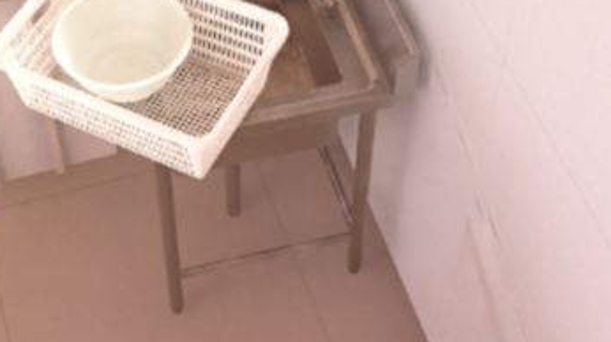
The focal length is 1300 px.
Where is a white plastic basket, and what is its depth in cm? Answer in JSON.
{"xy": [209, 150], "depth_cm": 265.9}
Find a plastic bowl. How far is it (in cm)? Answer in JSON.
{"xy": [143, 34], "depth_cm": 296.9}
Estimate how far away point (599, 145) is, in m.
2.066
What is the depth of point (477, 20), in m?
2.468
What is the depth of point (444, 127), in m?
2.810
